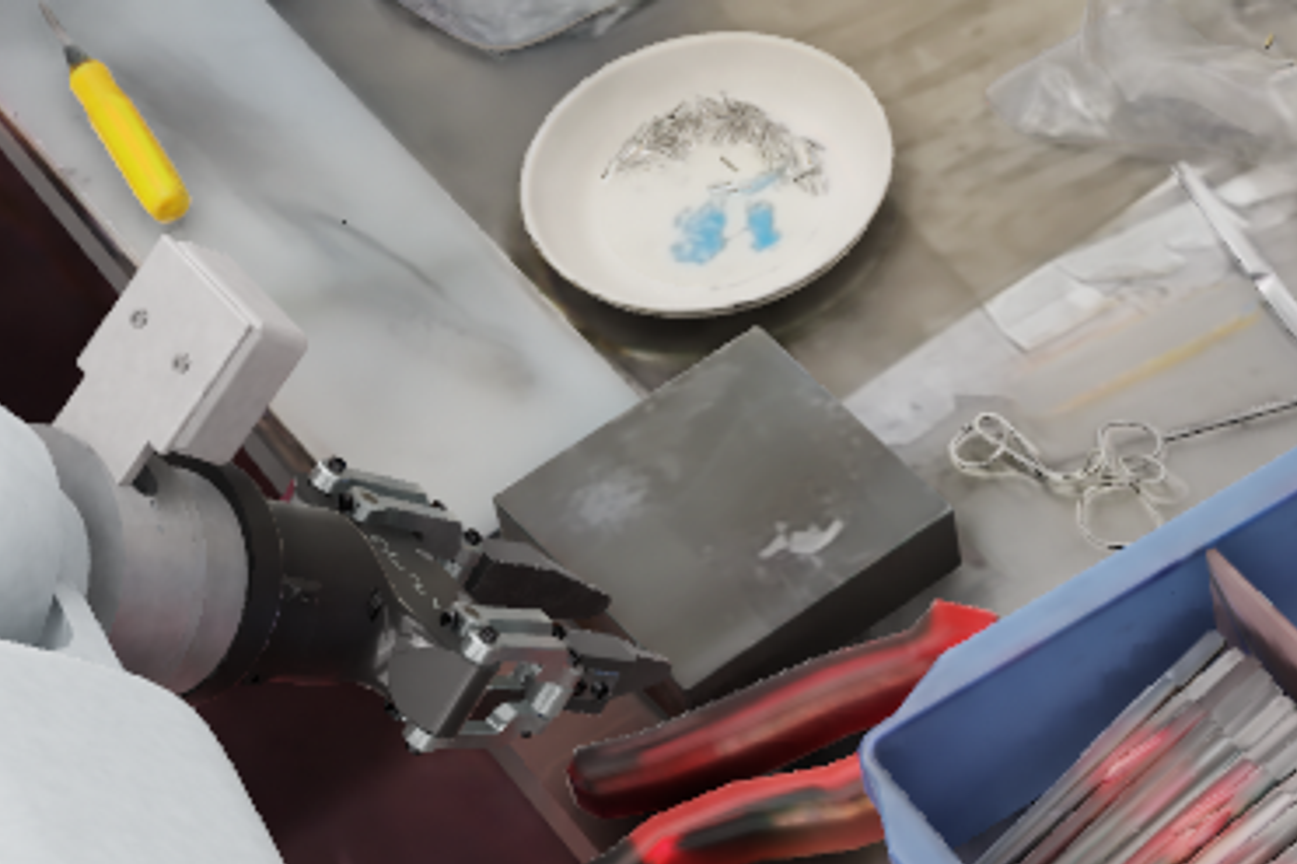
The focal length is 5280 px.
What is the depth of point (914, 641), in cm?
159.0
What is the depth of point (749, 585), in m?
1.604
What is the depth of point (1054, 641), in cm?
151.9
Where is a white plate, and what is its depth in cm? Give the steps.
Location: (669, 239)
Edge pixels: (520, 174), (890, 174)
Span in the image = 890 - 520 = 370 px
Real span ~ 12.2 cm
Distance from the camera = focal length * real span / span in the image = 5280 * 12.2 / 370 = 174.1 cm
